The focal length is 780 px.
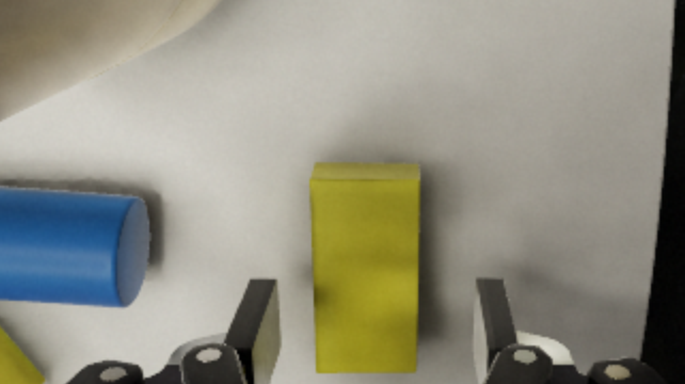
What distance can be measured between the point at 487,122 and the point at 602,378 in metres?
0.085

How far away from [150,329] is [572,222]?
131mm

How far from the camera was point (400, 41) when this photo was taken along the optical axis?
211mm

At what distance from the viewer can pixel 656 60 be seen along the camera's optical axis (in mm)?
207

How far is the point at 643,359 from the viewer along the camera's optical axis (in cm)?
63.6

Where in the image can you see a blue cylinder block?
(48,257)

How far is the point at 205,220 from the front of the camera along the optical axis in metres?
0.233

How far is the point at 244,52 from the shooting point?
0.215 metres

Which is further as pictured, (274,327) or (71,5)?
(274,327)

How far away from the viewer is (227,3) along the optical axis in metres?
0.211

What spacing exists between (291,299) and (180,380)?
2.78 inches

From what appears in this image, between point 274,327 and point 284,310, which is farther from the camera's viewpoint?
point 284,310

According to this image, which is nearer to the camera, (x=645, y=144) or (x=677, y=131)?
(x=645, y=144)

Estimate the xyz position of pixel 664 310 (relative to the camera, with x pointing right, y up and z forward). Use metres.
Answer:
(0.418, -0.154, 0.993)

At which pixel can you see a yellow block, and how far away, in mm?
[363, 306], 222 mm

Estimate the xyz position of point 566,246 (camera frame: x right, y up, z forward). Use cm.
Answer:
(6.6, -1.6, 22.8)

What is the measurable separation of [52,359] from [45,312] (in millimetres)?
16

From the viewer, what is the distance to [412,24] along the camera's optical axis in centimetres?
20.9

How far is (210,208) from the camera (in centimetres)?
23.1
